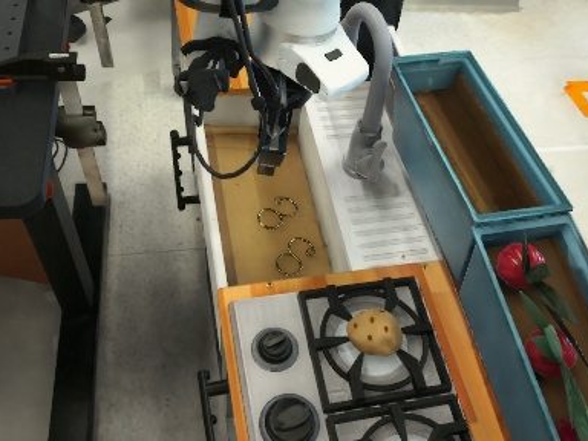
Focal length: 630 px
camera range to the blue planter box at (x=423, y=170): 28 inches
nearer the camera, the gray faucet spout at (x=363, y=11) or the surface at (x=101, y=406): the gray faucet spout at (x=363, y=11)
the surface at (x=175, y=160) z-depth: 43 inches
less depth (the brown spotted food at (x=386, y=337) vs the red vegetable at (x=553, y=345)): the red vegetable
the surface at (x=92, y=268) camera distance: 53 inches
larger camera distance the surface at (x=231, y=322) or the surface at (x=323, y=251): the surface at (x=323, y=251)
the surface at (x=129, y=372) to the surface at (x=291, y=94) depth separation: 24 inches
